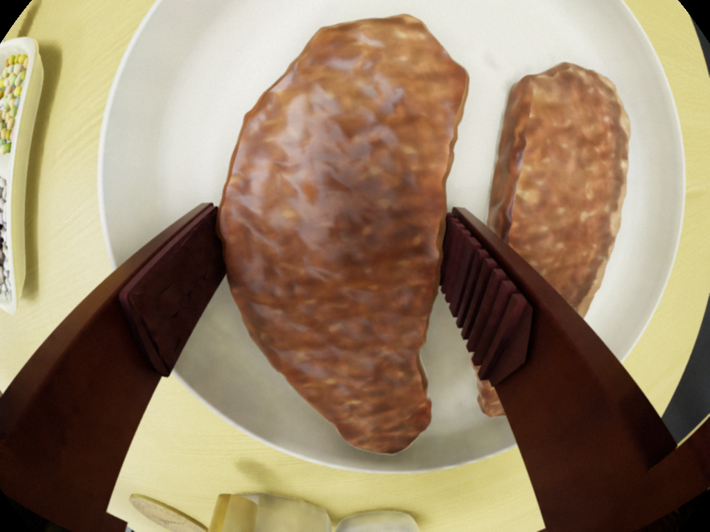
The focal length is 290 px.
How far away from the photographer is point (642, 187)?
80 millimetres

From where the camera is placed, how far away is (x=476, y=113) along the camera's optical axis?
0.08 meters

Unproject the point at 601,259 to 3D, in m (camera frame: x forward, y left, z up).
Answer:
(0.081, -0.092, 0.002)

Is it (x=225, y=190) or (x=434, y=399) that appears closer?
(x=225, y=190)

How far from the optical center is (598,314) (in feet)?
0.33

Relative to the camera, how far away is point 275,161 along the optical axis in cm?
6.7

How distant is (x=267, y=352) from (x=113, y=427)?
5.4 centimetres

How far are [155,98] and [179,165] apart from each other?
0.02 metres

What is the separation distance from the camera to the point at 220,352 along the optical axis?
0.09 metres

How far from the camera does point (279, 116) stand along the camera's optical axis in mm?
63

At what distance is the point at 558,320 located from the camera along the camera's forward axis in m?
0.03

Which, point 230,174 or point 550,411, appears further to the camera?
point 230,174

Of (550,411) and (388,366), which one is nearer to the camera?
(550,411)

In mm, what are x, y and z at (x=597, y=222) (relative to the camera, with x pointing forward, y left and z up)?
(76, -86, 15)

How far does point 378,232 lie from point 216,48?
8.0cm

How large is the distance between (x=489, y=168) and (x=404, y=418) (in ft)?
0.29

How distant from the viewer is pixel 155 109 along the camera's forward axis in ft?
0.21
